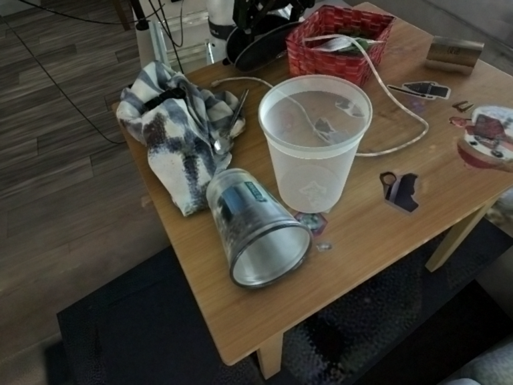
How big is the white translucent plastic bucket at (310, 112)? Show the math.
True size ≈ 15.4 cm
Opposite edges: (281, 196), (330, 75)
Apparent size = √((330 − 281)² + (196 − 75)²) = 131 px
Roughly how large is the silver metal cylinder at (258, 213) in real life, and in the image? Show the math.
True size ≈ 13.5 cm
Opposite edges: (246, 170), (278, 280)
Apparent size = √((278 − 246)² + (280 − 170)²) = 115 px
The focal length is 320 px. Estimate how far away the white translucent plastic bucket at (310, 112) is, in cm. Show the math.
Depth = focal length × true size / apparent size = 320 × 15.4 / 131 = 37.6 cm
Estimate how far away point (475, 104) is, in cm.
49.8
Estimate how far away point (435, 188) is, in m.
0.418
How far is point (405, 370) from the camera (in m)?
1.090
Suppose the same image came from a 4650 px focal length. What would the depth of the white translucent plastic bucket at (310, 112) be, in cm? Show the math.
Depth = focal length × true size / apparent size = 4650 × 15.4 / 131 = 546.6 cm
